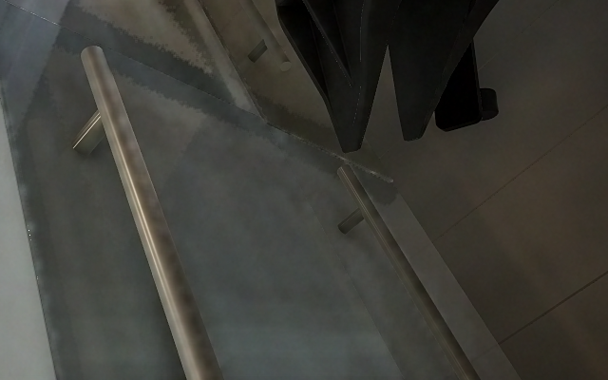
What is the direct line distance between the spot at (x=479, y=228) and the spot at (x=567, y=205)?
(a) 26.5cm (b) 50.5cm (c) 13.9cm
c
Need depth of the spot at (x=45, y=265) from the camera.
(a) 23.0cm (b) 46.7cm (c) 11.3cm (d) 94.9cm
a
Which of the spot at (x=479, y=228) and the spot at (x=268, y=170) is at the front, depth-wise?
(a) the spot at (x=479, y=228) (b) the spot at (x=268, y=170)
b
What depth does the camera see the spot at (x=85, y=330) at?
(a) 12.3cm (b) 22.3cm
b
